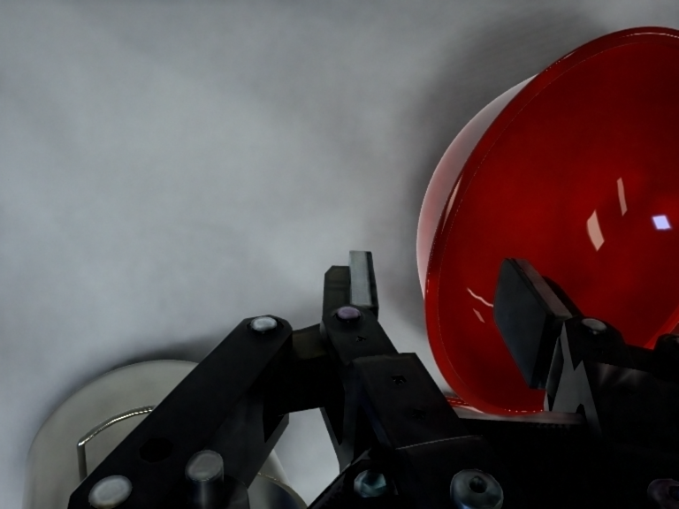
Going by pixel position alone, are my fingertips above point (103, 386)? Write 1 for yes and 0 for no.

1.

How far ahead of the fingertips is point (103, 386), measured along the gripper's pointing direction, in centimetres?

1.0 centimetres.

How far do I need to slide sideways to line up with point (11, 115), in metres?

0.126 metres to the left.

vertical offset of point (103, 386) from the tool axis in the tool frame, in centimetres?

4.7 centimetres down.

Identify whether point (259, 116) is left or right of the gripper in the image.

Left.

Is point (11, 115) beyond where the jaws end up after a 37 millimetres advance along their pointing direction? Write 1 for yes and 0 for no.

0

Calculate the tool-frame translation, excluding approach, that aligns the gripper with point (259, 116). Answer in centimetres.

5.6 centimetres to the left; 4.2 centimetres up.

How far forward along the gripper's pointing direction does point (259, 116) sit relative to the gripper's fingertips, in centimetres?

4.8 centimetres.

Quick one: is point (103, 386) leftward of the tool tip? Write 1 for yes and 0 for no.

1

